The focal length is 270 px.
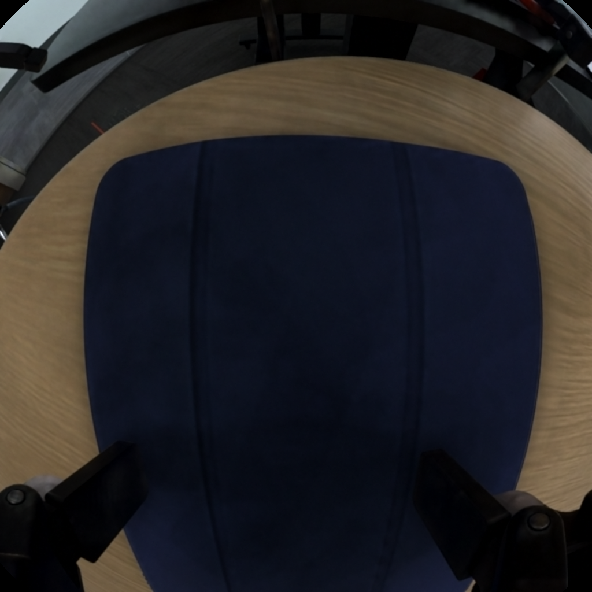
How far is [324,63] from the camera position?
10.9 centimetres

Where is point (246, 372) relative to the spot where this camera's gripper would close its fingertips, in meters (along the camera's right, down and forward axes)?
(-0.010, -0.031, 0.006)

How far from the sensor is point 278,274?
0.285 ft

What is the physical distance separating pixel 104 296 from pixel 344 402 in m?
0.10

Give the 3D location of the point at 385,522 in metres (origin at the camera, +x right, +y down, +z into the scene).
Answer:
(0.036, 0.091, 0.080)

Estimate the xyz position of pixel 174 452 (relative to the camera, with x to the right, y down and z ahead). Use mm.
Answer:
(-46, 59, 85)

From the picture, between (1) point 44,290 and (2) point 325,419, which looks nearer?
(2) point 325,419

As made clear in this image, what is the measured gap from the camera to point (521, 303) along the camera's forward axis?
0.08 meters

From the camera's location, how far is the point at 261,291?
0.09m

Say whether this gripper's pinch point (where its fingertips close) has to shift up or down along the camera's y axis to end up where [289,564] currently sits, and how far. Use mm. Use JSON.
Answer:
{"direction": "down", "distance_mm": 62}

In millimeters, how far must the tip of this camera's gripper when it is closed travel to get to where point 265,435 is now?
11

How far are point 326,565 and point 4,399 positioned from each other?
221 millimetres

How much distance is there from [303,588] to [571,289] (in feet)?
0.68

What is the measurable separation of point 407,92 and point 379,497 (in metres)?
0.18

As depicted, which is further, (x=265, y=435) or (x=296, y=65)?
(x=296, y=65)

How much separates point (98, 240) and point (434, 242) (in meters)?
0.13

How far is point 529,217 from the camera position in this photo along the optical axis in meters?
0.09

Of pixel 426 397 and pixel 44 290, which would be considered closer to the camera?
pixel 426 397

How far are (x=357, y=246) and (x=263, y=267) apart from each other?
0.102ft

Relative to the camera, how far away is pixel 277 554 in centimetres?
8.0

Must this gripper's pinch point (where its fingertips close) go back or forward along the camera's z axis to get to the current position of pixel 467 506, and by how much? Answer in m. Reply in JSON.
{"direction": "back", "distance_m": 0.041}

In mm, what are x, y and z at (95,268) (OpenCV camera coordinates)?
(-80, -11, 89)

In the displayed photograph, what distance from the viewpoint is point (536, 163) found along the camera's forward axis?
102 millimetres

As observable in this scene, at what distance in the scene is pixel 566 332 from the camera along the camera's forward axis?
3.76 inches

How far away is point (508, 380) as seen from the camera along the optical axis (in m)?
0.08
